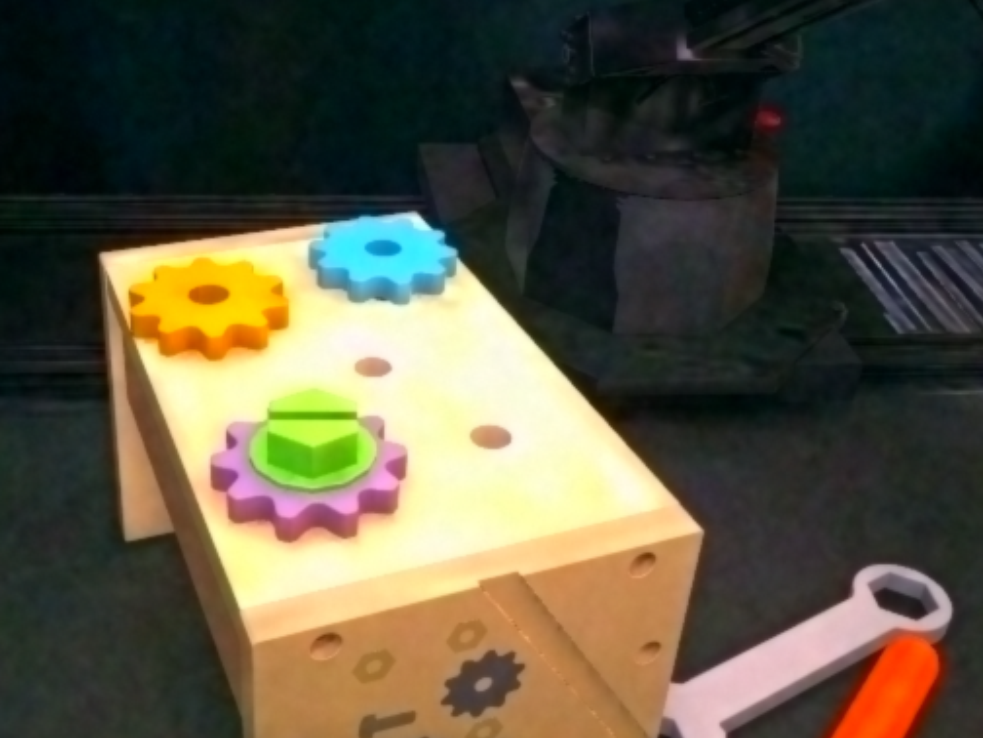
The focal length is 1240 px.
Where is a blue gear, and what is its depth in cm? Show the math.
Pixel: (389, 250)
Opposite edges: (308, 260), (455, 260)
Apparent size = 455 − 308 = 147 px
Actual size ≈ 5.3 cm
Distance from the camera = focal length × actual size ÷ apparent size = 1240 × 5.3 ÷ 147 = 44.7 cm
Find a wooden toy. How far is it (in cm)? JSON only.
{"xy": [352, 703], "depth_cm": 31.5}
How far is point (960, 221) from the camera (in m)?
0.81
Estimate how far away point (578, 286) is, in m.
0.60
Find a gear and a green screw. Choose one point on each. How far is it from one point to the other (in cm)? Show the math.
Gear: pixel (180, 319), depth ≈ 39.7 cm
Green screw: pixel (324, 455), depth ≈ 32.6 cm
Gap in the image plane ≈ 6.3 cm
Depth gap = 39.7 − 32.6 = 7.1 cm
Total distance = √(gap in the image plane² + depth gap²) = √(6.3² + 7.1²) = 9.5 cm
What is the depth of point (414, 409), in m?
0.38
